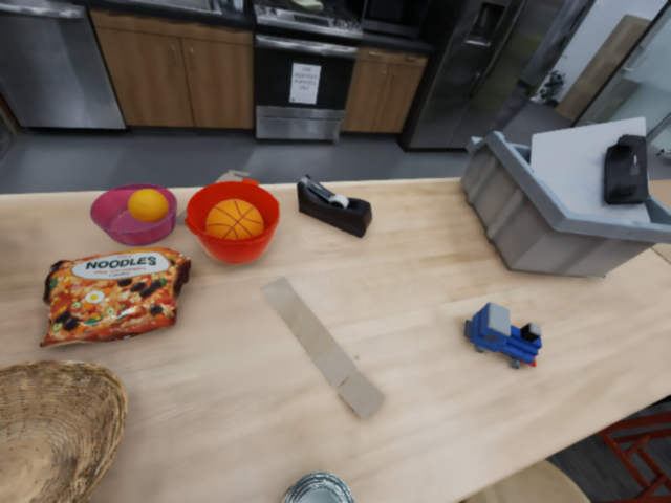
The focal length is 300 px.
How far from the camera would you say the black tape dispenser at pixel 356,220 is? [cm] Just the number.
56.1
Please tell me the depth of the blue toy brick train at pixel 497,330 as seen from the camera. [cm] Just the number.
42.8
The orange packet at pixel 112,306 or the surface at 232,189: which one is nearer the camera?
orange packet at pixel 112,306
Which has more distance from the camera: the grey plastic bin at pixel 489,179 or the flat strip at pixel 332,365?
grey plastic bin
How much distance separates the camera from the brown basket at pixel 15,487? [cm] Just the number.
27.8
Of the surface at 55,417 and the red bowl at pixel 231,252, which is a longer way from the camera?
red bowl at pixel 231,252
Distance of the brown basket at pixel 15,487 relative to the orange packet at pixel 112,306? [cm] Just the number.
17.8
